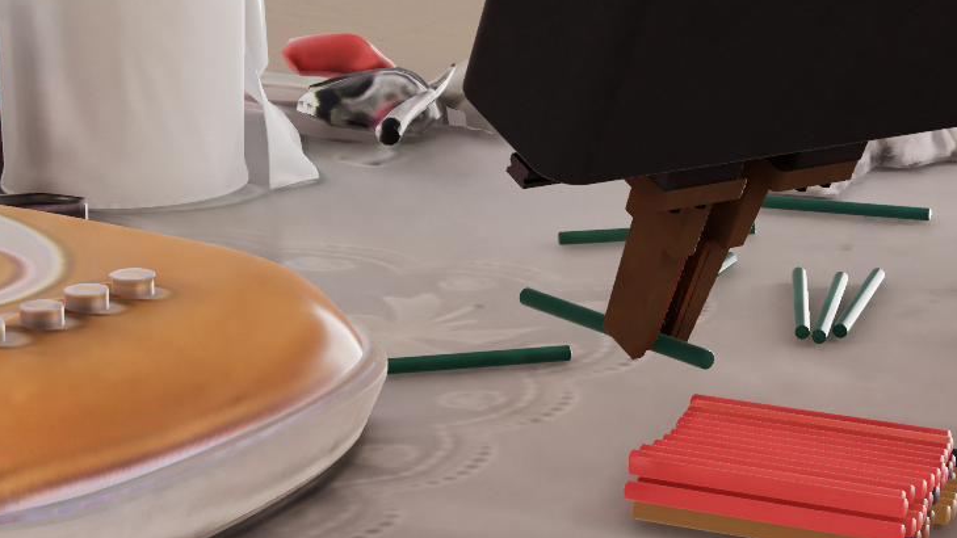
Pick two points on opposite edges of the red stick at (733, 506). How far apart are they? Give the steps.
True size: about 7.6 cm
Edges: (623, 489), (904, 534)
Size in pixels = sqrt((904 - 623)^2 + (534 - 489)^2) = 285 px
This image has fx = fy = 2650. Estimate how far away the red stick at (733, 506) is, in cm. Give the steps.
Distance from the camera = focal length * true size / size in pixels = 2650 * 7.6 / 285 = 70.7 cm
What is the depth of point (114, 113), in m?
1.006
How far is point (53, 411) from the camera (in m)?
0.627
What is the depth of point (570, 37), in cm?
56.9
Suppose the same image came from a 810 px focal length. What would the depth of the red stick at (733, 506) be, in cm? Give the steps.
Distance from the camera = focal length * true size / size in pixels = 810 * 7.6 / 285 = 21.6 cm
